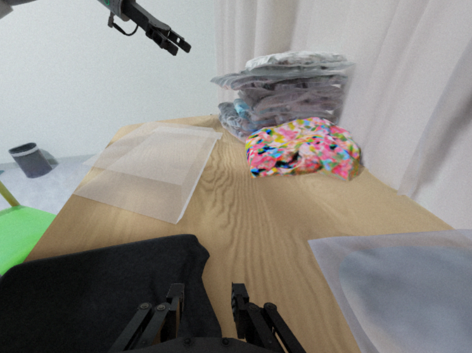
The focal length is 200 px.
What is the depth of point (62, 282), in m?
0.235
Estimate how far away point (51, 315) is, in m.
0.206
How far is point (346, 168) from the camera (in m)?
0.371
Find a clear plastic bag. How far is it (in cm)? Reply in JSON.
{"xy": [151, 172], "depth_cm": 35.3}
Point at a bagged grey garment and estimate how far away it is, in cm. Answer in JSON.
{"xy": [286, 83], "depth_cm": 41.7}
